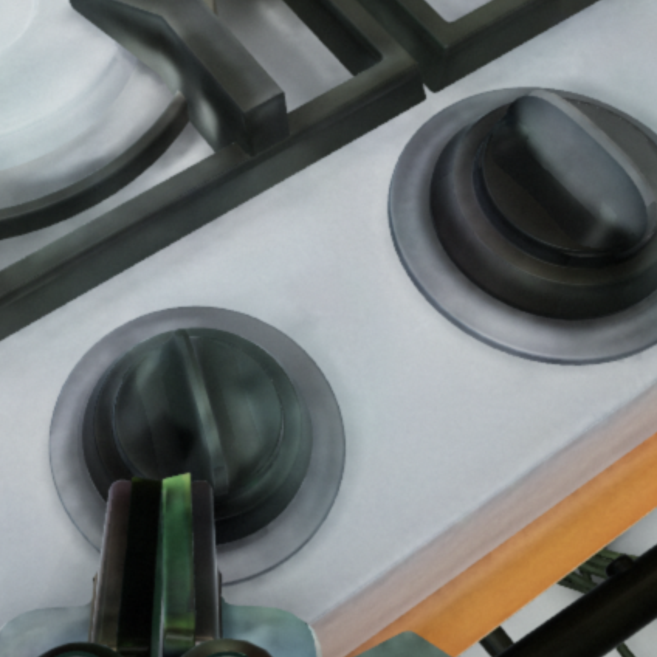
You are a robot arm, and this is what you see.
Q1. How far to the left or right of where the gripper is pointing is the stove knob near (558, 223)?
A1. Something like 68 mm right.

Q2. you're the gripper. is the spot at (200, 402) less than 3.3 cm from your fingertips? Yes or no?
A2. Yes

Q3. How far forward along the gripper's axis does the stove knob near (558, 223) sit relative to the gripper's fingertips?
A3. 42 mm or so.

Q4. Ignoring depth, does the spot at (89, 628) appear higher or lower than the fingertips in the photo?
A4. The spot at (89, 628) is lower in the photo.

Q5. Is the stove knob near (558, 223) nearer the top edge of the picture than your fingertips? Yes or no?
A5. Yes.

